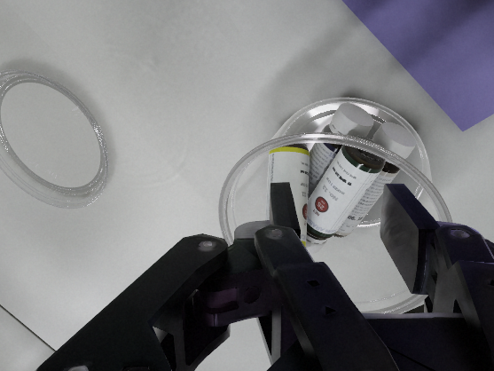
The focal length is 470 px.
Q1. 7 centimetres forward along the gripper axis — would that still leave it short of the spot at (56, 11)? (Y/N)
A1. Y

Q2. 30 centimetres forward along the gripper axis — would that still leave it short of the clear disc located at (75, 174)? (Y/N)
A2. N

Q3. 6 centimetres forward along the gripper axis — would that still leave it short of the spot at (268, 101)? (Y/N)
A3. Y

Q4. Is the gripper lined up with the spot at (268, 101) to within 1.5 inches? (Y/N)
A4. Y

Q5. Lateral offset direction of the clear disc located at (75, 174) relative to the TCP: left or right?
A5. left

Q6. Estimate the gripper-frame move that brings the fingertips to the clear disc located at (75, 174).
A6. 17.1 centimetres left, 6.5 centimetres down, 19.9 centimetres forward

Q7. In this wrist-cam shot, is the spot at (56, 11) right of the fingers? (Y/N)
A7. N

